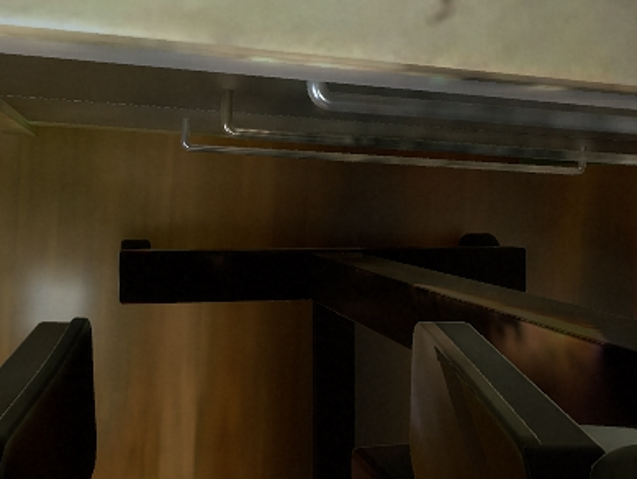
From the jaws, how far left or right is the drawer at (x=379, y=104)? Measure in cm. 5.8 centimeters to the right
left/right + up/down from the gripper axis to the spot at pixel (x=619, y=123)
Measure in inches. 6.8 inches to the right, 1.2 inches up
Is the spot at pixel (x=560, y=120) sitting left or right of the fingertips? right
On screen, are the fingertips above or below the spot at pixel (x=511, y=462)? above
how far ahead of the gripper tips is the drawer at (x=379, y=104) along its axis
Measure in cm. about 19.1 centimeters
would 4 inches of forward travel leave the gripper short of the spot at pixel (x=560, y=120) yes
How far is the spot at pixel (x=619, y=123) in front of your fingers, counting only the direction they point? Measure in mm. about 215 millimeters
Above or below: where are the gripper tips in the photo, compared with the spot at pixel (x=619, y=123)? below
